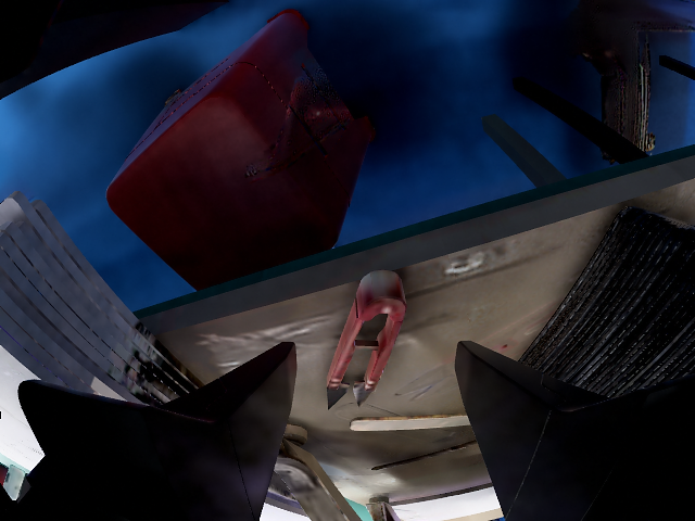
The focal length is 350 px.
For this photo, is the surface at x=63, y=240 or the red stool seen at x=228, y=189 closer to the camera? surface at x=63, y=240
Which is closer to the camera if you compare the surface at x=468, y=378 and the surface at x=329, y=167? surface at x=468, y=378
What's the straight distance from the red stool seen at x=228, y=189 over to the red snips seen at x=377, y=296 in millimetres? 368
